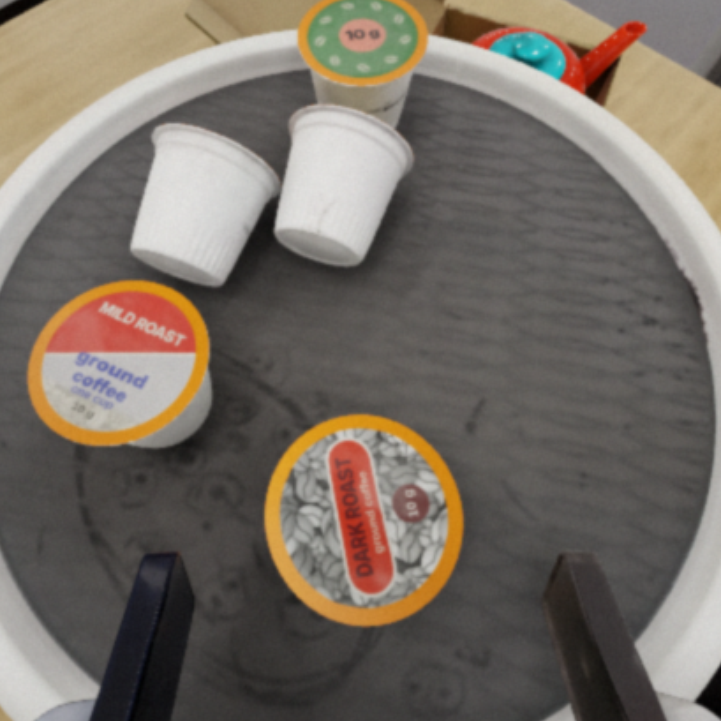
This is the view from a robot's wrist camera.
Input: If the end effector travels 80 cm straight along where it's pointed, does it stop short of the red toy teapot at pixel (580, 80)? True or false?
Output: false
Input: If the end effector travels 4 cm straight along where it's pointed, does it stop short of pixel (418, 312)? True or false?
Output: true
Input: Where does the red toy teapot at pixel (580, 80) sit, left or right, with respect to the gripper? Use a full sentence.
Output: To bring the tool in line with the red toy teapot at pixel (580, 80), nudge it right.
